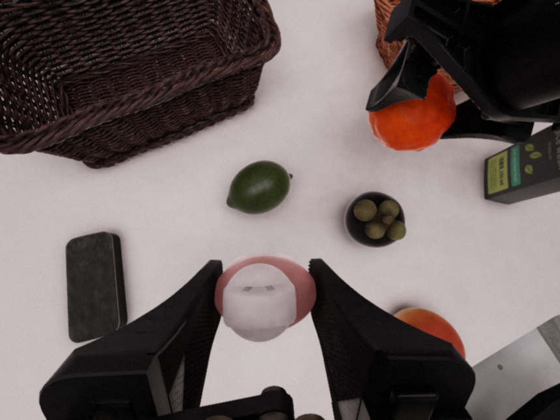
Say the depth of the dark board eraser near (98,316). I need it in mm.
235 millimeters

please estimate depth for the green lemon-shaped fruit near (260,179)
I need it in mm.
240 millimeters

What's the z-distance of the dark mangosteen near (361,218) from the camera, in mm?
242 millimeters

Could you estimate how far the surface at (29,344) is from the camera, in mm?
239 millimeters

Tell me the distance from the camera to the dark brown wicker basket near (158,115). I need it in mm.
247 millimeters

